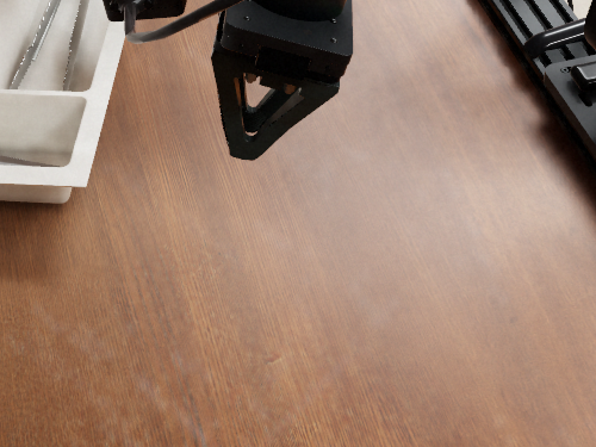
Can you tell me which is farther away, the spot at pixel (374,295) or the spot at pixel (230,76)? the spot at pixel (374,295)
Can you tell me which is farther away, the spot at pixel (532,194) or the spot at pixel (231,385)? the spot at pixel (532,194)
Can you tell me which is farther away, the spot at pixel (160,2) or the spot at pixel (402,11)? the spot at pixel (402,11)
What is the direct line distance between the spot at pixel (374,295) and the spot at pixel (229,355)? 10.9 cm
